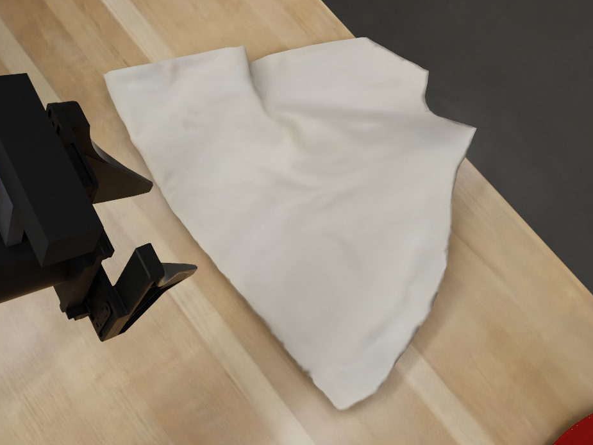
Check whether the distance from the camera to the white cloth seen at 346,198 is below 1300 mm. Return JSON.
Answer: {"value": true}
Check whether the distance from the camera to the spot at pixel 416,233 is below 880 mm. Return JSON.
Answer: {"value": true}
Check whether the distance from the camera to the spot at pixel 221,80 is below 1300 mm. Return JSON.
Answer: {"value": true}
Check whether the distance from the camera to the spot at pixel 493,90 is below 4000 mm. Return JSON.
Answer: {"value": true}
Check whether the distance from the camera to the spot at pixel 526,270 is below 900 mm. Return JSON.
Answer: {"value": true}
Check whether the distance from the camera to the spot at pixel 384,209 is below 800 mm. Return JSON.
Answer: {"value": true}
